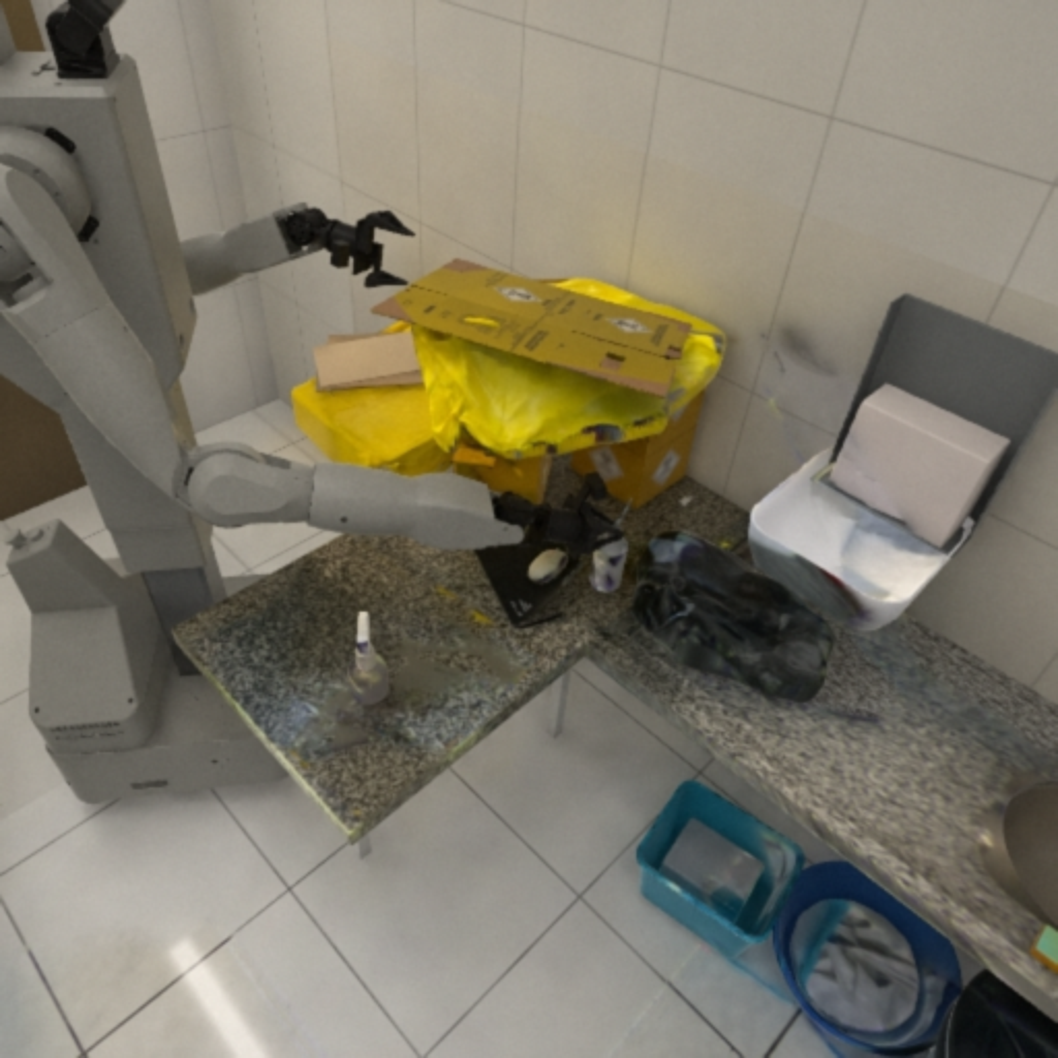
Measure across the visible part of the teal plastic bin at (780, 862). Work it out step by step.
Physical size ≈ 27.4 cm
Edges: (681, 923), (753, 816)
Apparent size = √((753 - 681)² + (923 - 816)²) = 129 px
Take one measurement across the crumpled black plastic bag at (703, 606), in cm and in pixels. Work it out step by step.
Physical size ≈ 35.8 cm
Edges: (636, 573), (826, 668)
Apparent size = √((826 - 636)² + (668 - 573)²) = 212 px
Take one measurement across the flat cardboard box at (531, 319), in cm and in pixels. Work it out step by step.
Physical size ≈ 46.4 cm
Edges: (410, 285), (671, 359)
Apparent size = √((671 - 410)² + (359 - 285)²) = 271 px
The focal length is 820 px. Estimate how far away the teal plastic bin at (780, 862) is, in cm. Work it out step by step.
Depth = focal length · physical size / apparent size = 820 · 27.4 / 129 = 174.2 cm
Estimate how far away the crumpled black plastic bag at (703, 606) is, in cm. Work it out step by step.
Depth = focal length · physical size / apparent size = 820 · 35.8 / 212 = 138.5 cm
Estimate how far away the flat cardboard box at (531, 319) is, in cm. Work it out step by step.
Depth = focal length · physical size / apparent size = 820 · 46.4 / 271 = 140.4 cm
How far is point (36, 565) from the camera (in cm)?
163.7
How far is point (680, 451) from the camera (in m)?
1.72
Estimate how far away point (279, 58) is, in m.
2.17
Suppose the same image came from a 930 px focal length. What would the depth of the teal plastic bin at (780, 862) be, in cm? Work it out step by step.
Depth = focal length · physical size / apparent size = 930 · 27.4 / 129 = 197.5 cm
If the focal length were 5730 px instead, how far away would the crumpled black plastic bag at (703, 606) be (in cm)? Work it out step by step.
Depth = focal length · physical size / apparent size = 5730 · 35.8 / 212 = 967.6 cm
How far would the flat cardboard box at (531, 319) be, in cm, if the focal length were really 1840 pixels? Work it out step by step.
Depth = focal length · physical size / apparent size = 1840 · 46.4 / 271 = 315.0 cm
